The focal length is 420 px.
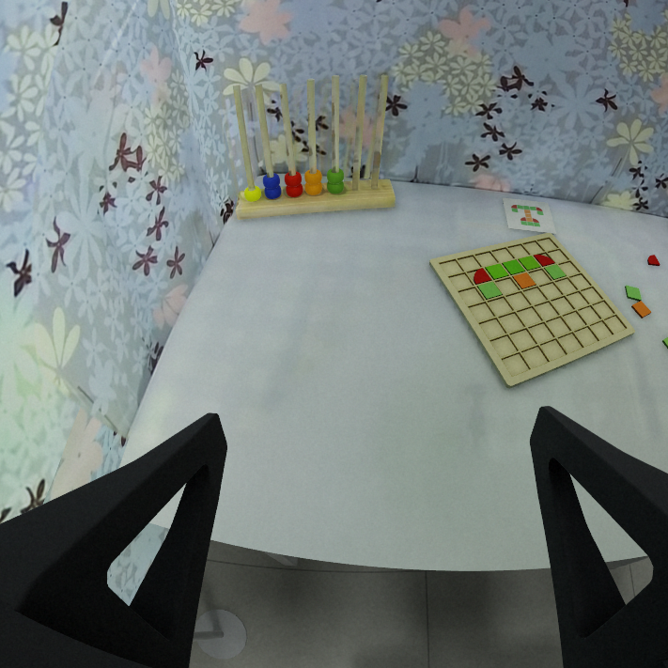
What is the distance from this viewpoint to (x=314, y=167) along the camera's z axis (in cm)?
62.0

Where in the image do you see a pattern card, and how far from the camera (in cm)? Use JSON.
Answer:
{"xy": [520, 218], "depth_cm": 62.6}

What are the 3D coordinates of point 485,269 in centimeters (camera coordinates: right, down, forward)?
(20.9, -8.9, 54.9)

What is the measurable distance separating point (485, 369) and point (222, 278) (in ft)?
1.218

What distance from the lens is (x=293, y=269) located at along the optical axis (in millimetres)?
578

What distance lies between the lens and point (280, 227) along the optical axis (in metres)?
0.638

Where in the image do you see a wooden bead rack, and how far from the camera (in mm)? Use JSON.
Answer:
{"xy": [370, 193], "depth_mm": 648}

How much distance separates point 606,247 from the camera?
580mm

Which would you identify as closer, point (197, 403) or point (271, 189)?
point (197, 403)

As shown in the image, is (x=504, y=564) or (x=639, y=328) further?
(x=639, y=328)

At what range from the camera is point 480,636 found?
2.695 ft

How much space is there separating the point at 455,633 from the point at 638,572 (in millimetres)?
562

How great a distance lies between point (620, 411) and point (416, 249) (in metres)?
0.358

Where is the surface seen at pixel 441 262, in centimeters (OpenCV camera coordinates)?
(14.8, -9.9, 56.1)

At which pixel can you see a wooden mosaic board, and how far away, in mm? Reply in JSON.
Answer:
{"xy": [555, 335], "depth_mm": 472}

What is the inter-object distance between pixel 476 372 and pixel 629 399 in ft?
0.656

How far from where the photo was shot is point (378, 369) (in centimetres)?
47.0

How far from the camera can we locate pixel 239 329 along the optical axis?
1.698 ft

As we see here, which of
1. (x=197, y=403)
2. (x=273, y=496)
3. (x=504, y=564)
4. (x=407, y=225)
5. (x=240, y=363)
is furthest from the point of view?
(x=407, y=225)

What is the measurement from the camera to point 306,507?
0.379m
